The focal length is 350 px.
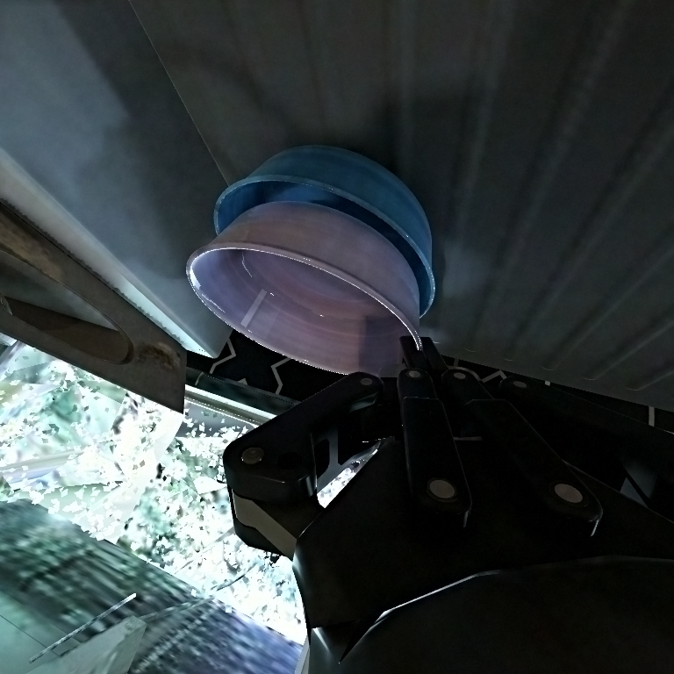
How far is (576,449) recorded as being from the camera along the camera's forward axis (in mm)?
105

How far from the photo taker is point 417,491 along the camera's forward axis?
0.231 feet

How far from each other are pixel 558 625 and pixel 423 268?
6.67 inches

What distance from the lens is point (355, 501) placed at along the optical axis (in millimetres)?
76

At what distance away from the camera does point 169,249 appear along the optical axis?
0.297m

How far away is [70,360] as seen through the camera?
0.256 m

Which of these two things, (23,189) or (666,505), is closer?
(666,505)

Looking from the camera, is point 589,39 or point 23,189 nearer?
point 589,39

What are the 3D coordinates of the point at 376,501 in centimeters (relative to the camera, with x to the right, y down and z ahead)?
(0.9, 3.6, 7.6)

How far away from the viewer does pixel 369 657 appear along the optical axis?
0.135ft

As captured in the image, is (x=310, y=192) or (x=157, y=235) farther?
(x=157, y=235)

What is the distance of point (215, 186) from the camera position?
1.080 ft

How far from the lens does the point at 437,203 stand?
0.169 meters

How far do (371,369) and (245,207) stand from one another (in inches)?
4.45

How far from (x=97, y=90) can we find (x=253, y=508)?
25.6 centimetres

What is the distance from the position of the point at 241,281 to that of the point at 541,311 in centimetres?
18.0

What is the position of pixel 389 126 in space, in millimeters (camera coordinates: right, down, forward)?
(21, -86, 143)

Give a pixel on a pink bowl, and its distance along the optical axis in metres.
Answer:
(275, 268), 0.203 metres
